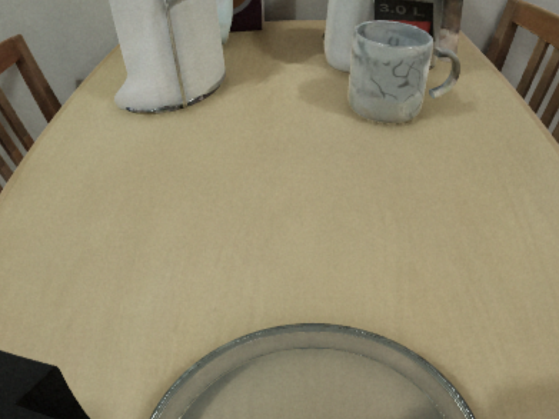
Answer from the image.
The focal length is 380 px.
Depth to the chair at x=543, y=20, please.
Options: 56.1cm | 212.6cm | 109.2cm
56.1cm
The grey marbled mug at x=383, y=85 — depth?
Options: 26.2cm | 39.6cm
39.6cm
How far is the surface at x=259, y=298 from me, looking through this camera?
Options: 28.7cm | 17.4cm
28.7cm
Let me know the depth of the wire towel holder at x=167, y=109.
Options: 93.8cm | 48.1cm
48.1cm
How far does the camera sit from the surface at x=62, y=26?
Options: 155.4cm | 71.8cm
71.8cm
